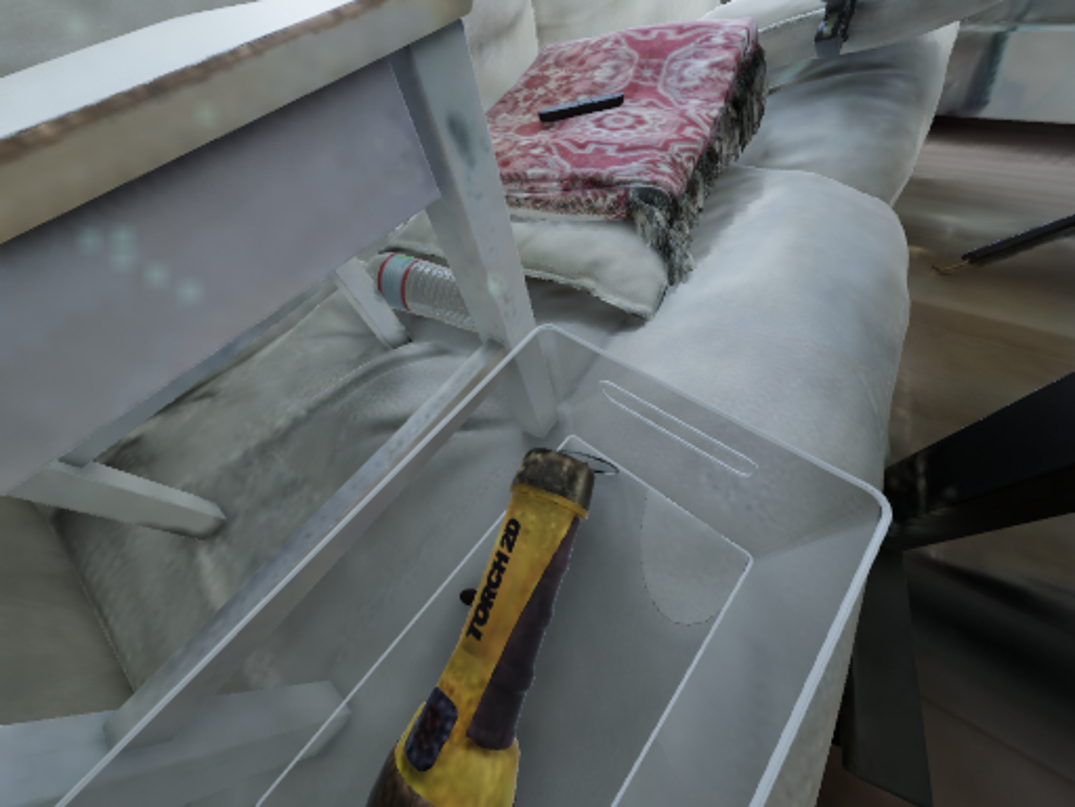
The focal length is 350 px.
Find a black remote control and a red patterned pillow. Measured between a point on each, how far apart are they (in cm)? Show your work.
Black remote control: at (557, 116), depth ≈ 45.0 cm
Red patterned pillow: at (725, 66), depth ≈ 43.6 cm
Gap across the image ≈ 21.5 cm
Depth gap = 45.0 − 43.6 = 1.4 cm
Distance = √(gap across the image² + depth gap²) = √(21.5² + 1.4²) = 21.5 cm
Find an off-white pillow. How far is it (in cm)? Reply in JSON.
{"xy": [626, 257], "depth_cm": 36.5}
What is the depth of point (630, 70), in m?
0.47
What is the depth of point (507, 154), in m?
0.42
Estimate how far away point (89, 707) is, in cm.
26.7
